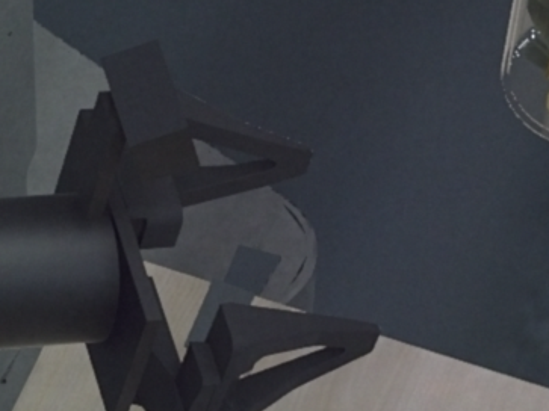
Quick one: depth of the surface at (x=86, y=318)? Use a full sentence. The surface at (x=86, y=318) appears at a camera distance of 1.25 m.
how far away is the surface at (x=331, y=324) from the camera in this shot
Use a full sentence. From the lens, the surface at (x=331, y=324) is about 1.26 m away.
Using depth, how far is the surface at (x=223, y=402) from the surface at (x=94, y=194)? Use a full sentence. Between the surface at (x=223, y=402) and the surface at (x=94, y=194), the distance is 0.10 m.
Of the two, the surface at (x=434, y=390) and the surface at (x=94, y=194), which is closest to the camera? Use a full sentence. Looking at the surface at (x=434, y=390) and the surface at (x=94, y=194), the camera sits closer to the surface at (x=94, y=194).
